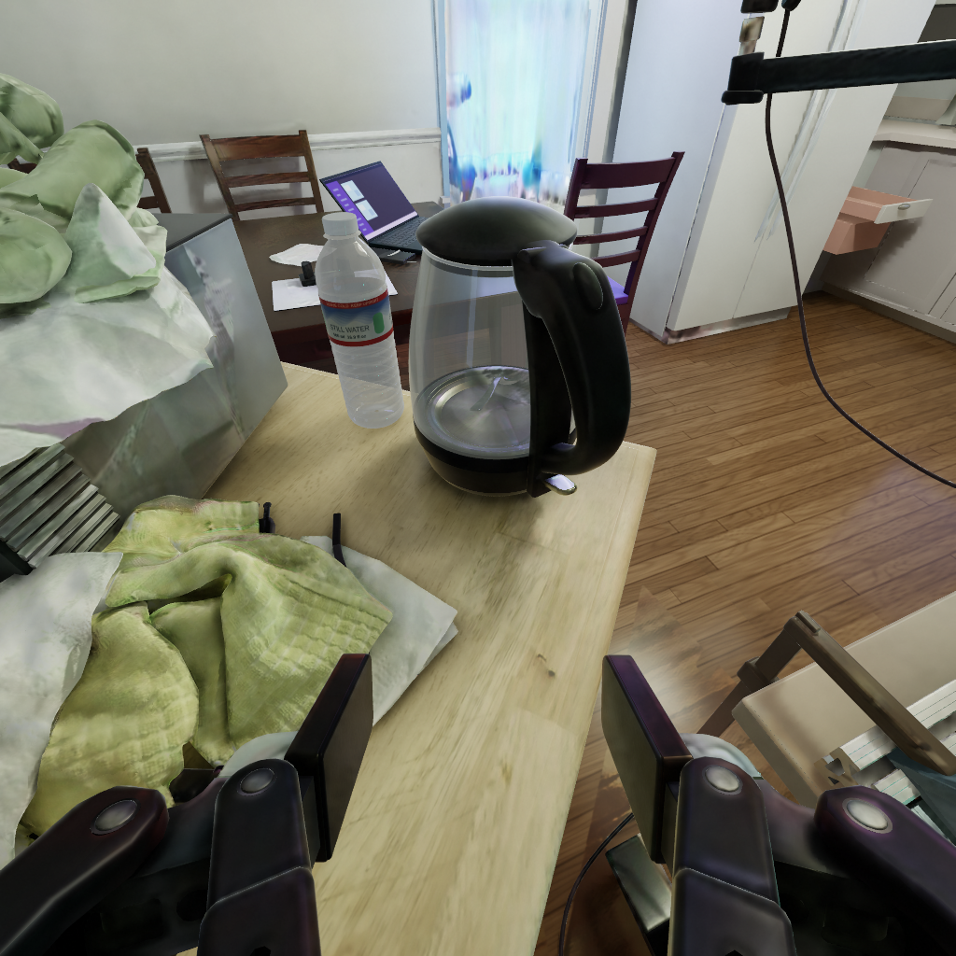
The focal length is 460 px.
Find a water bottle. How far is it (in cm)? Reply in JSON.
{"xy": [344, 310], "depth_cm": 41.0}
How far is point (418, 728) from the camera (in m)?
0.281
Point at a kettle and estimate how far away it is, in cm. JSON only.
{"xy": [514, 274], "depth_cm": 29.7}
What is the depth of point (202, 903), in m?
0.071
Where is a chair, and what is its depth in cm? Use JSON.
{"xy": [651, 175], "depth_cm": 156.6}
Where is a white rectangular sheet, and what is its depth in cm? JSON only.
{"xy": [296, 299], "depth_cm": 114.7}
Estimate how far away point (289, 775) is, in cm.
7.5
